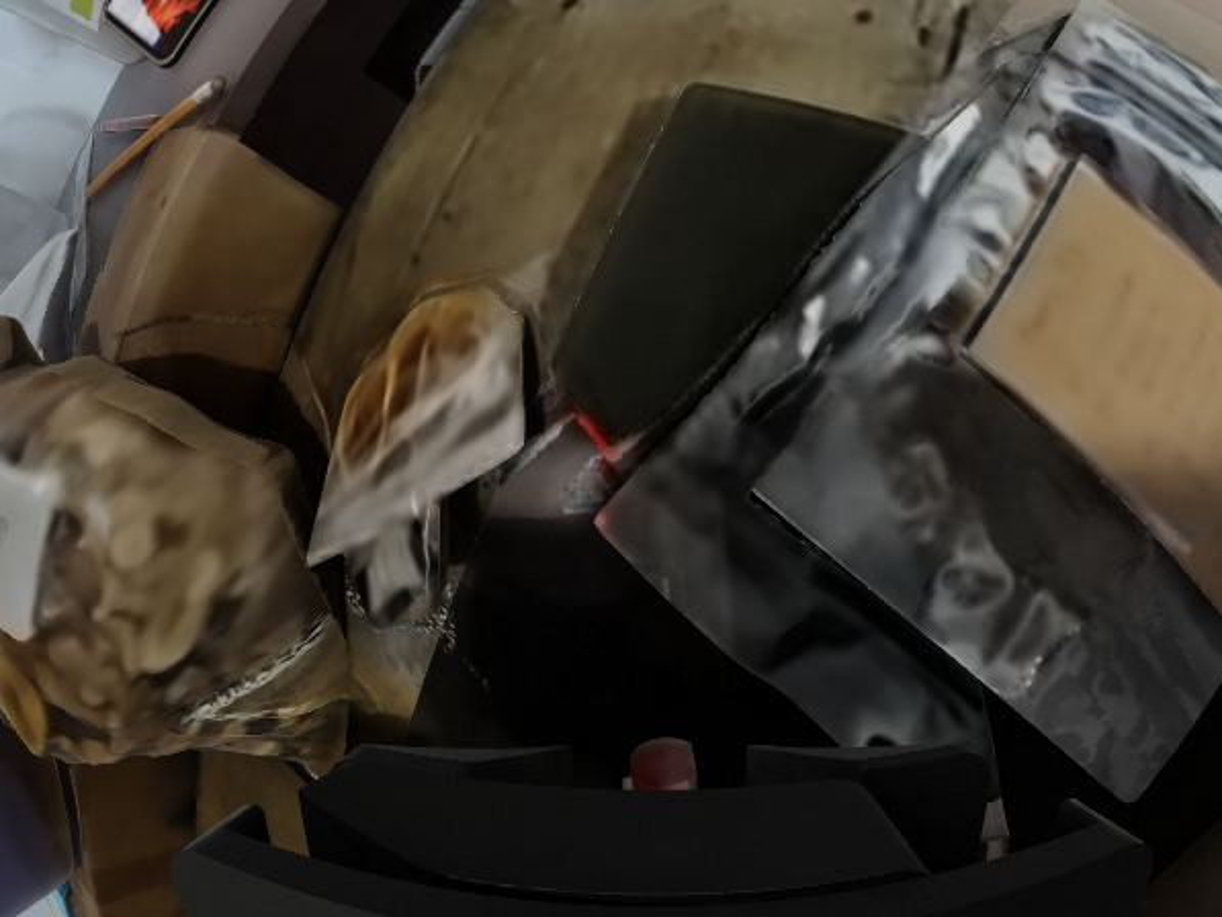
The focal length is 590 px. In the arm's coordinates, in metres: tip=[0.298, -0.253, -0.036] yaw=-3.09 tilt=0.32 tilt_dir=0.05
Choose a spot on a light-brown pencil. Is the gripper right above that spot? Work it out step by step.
Light-brown pencil: at (166, 119)
Where the gripper would land: (664, 764)
Gap right in the image ≈ -0.206 m
Gap up in the image ≈ 0.223 m
Image right, in the arm's axes = (cos(yaw), sin(yaw)) = (cos(-3.09), sin(-3.09)) = (-0.999, -0.052)
Image up, in the arm's axes = (-sin(yaw), cos(yaw)) = (0.052, -0.999)
Move = gap right × image right + gap up × image up = -0.206 × (-0.999, -0.052) + 0.223 × (0.052, -0.999) = (0.217, -0.212) m
Goal = tip + move = (0.298, -0.253) + (0.217, -0.212) = (0.515, -0.465) m
Distance to move = √(0.217² + (-0.212)²) = 0.303 m
Lined up (within 0.02 m)? 0.303 ≥ 0.02, so no
